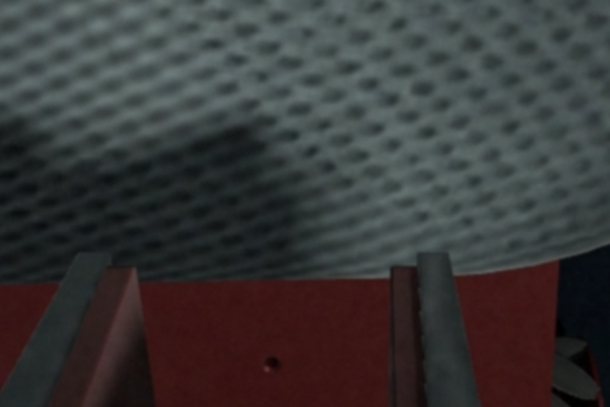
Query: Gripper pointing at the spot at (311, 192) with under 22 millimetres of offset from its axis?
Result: yes
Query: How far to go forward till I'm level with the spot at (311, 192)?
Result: approximately 1.8 inches
